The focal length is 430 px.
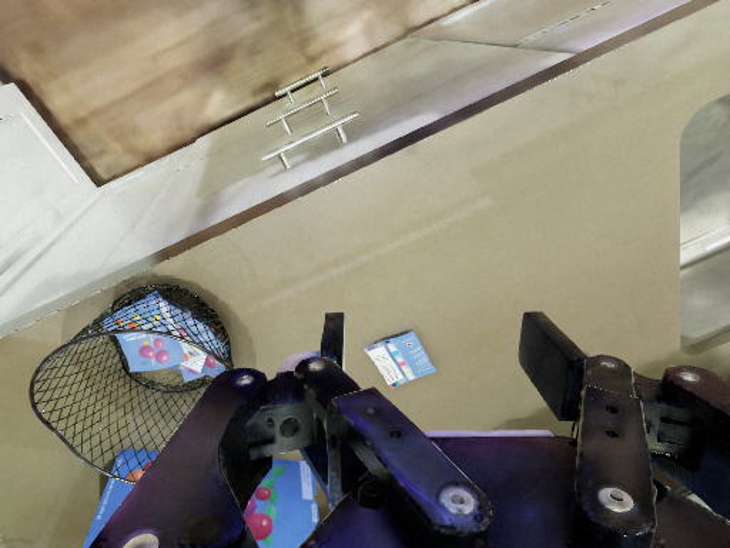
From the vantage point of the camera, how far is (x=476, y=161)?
443 millimetres

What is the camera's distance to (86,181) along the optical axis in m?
1.105

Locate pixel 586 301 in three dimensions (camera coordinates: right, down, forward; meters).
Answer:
(0.288, 0.036, 0.565)

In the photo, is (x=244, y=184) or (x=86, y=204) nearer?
(x=244, y=184)

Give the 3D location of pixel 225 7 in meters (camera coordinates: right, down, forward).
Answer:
(-0.351, -0.672, 1.099)

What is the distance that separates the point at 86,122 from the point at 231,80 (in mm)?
406

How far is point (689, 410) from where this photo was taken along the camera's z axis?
0.108m

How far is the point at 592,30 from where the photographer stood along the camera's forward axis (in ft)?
1.707

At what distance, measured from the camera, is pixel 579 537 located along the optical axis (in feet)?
0.232

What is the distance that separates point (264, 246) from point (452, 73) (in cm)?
37.9

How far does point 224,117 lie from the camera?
4.018 ft

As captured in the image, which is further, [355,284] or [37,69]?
[37,69]

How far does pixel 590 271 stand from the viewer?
0.541m

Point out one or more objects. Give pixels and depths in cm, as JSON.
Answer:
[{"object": "waste basket", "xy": [40, 417], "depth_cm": 37.7}]

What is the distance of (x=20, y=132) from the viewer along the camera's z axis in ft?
3.150

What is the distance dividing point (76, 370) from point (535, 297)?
545mm

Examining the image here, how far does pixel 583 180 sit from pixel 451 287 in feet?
0.607
